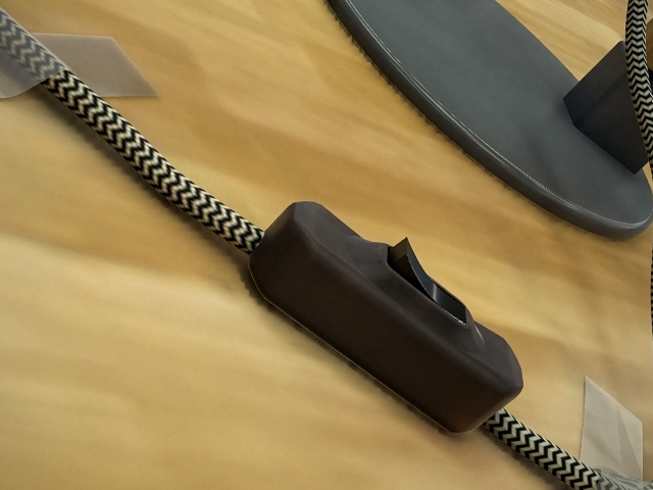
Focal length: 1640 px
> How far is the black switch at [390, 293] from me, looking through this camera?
About 32.7 cm
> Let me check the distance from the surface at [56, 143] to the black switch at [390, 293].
About 7.2 cm
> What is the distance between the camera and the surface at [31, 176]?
About 30.4 cm
